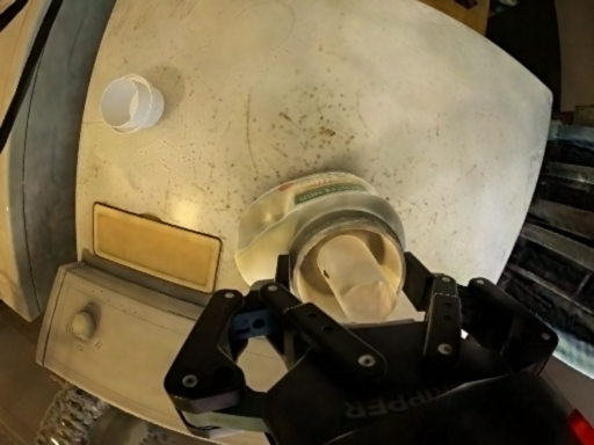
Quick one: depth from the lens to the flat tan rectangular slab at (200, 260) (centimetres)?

35.6 cm

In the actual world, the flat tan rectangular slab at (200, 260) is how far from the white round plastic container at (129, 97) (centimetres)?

24.8 cm

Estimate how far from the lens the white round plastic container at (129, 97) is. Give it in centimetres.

27.7 cm

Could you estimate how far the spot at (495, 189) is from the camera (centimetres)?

32.5 cm

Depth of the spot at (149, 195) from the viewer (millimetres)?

328 mm

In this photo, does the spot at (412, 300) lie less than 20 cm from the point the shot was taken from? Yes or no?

yes

